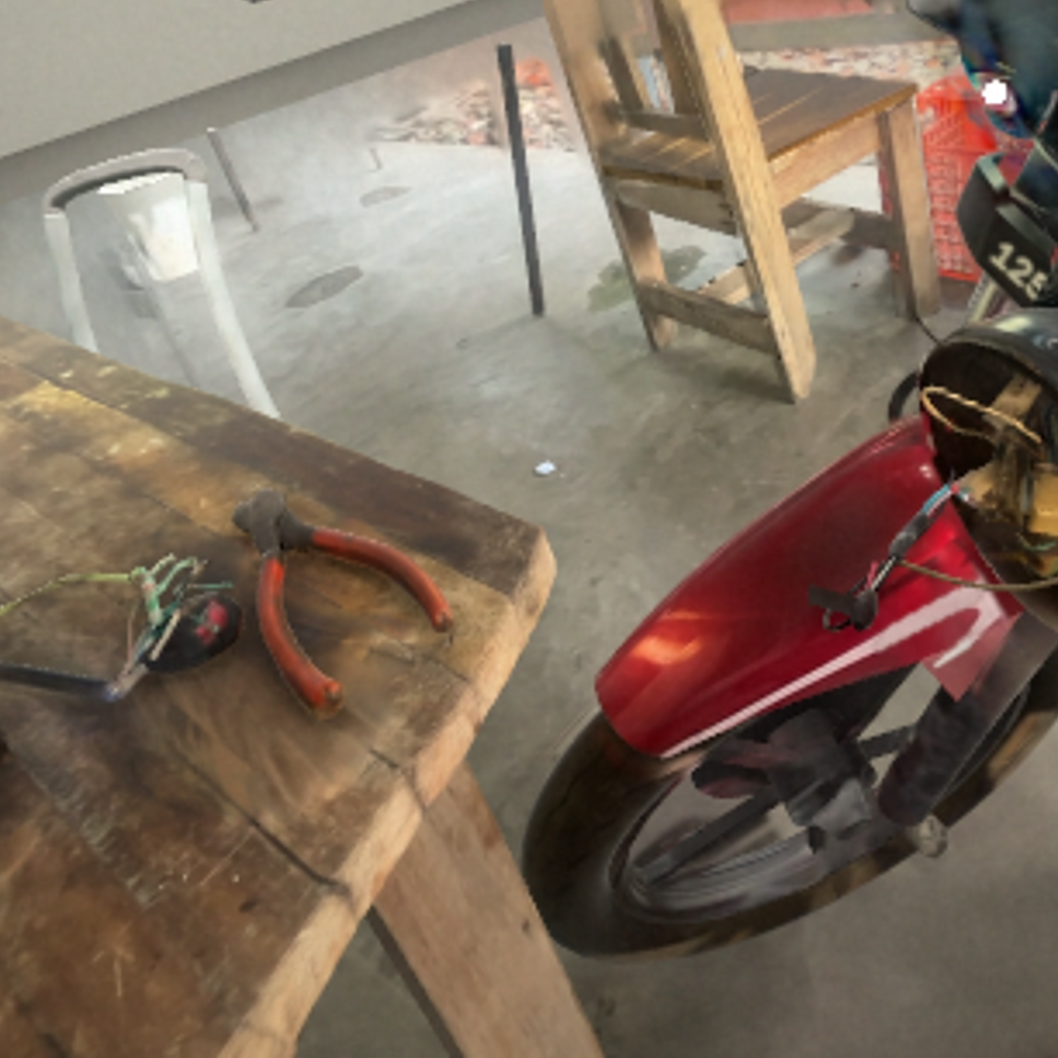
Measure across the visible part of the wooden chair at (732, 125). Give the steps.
Real size ≈ 62.3 cm
Opposite edges: (595, 169), (881, 79)
Size in the image = √((881 - 595)² + (169 - 79)²) = 300 px
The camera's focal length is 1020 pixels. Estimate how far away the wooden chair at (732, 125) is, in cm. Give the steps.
Distance from the camera = focal length · real size / size in the image = 1020 · 62.3 / 300 = 211.8 cm
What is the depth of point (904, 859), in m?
1.192
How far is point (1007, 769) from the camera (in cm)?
113.8
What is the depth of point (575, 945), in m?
0.969
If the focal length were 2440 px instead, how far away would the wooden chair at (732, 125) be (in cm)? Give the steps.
Distance from the camera = focal length · real size / size in the image = 2440 · 62.3 / 300 = 506.7 cm
